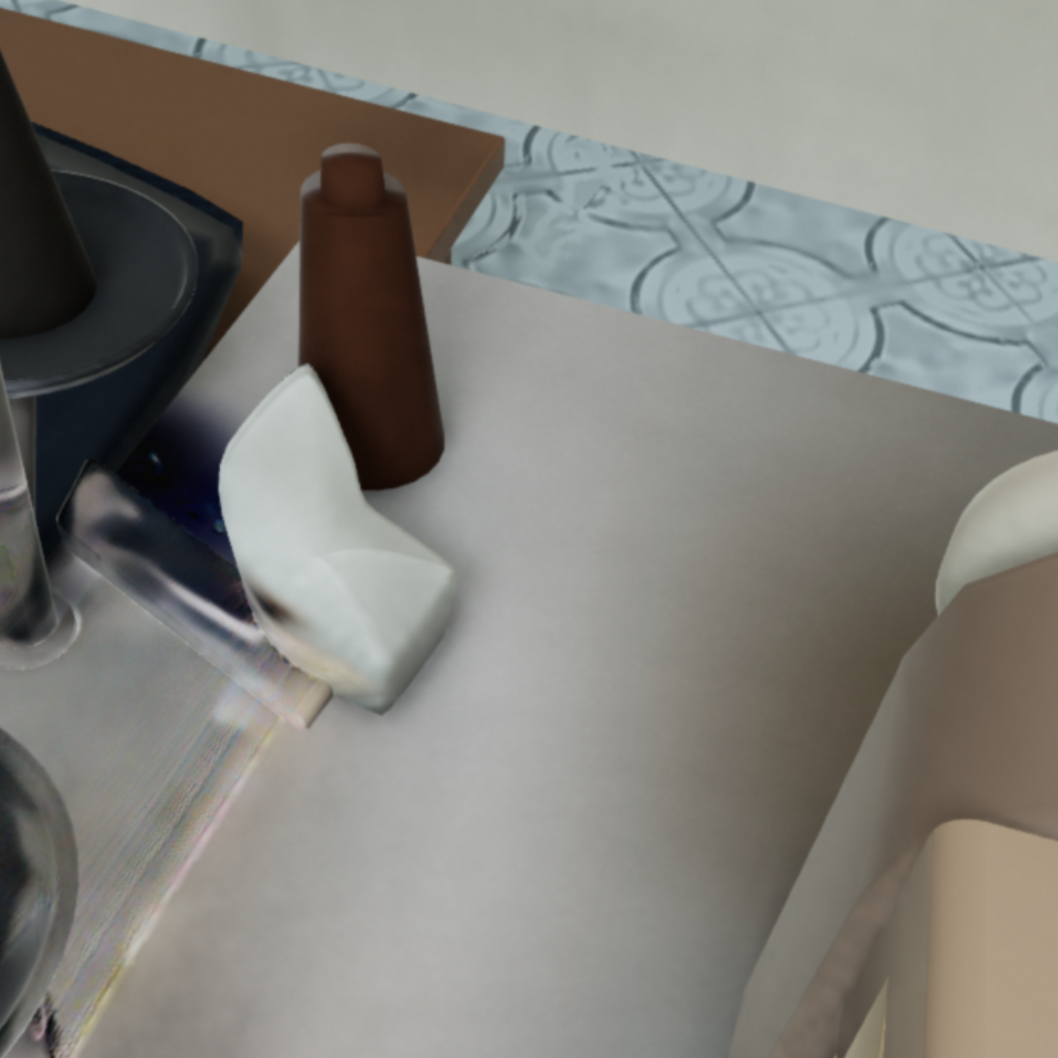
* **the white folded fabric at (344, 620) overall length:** 11 centimetres
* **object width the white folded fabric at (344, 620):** 6 centimetres
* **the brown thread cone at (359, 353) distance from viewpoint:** 49 centimetres
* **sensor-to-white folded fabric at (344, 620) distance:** 44 centimetres
